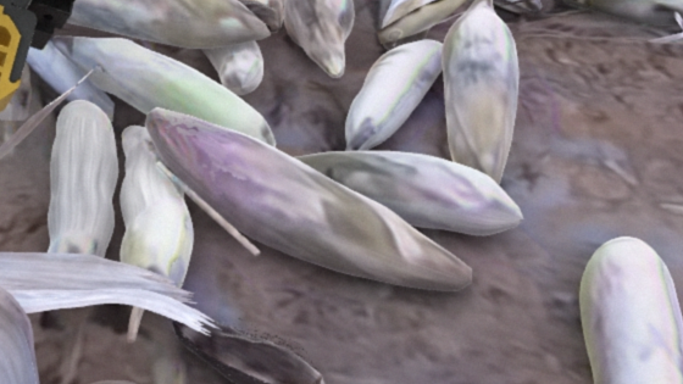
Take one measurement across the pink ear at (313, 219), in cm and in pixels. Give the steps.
Real span: about 23.5 cm
Edges: (147, 131), (447, 291)
Span in the image = sqrt((447 - 147)^2 + (291 - 131)^2) = 340 px
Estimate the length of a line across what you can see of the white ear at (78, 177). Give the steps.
Real span: about 4.8 cm
Edges: (50, 175), (116, 180)
Span in the image = sqrt((116 - 50)^2 + (180 - 175)^2) = 66 px
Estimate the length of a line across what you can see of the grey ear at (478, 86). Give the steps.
Real span: about 5.9 cm
Edges: (444, 86), (518, 86)
Span in the image = 518 - 444 = 74 px
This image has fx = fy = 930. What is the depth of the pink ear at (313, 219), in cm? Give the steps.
Distance from the camera = focal length * real span / span in the image = 930 * 23.5 / 340 = 64.3 cm
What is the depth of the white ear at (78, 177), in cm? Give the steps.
Distance from the camera = focal length * real span / span in the image = 930 * 4.8 / 66 = 67.6 cm
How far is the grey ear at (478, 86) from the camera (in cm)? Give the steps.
Distance from the camera = focal length * real span / span in the image = 930 * 5.9 / 74 = 74.1 cm
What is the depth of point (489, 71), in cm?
74.3
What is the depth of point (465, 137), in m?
0.714
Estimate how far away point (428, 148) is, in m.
0.759
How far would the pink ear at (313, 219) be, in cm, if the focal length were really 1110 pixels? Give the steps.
Distance from the camera = focal length * real span / span in the image = 1110 * 23.5 / 340 = 76.7 cm
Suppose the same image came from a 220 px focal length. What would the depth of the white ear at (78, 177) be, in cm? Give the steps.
Distance from the camera = focal length * real span / span in the image = 220 * 4.8 / 66 = 16.0 cm
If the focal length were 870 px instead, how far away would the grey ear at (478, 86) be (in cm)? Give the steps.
Distance from the camera = focal length * real span / span in the image = 870 * 5.9 / 74 = 69.4 cm
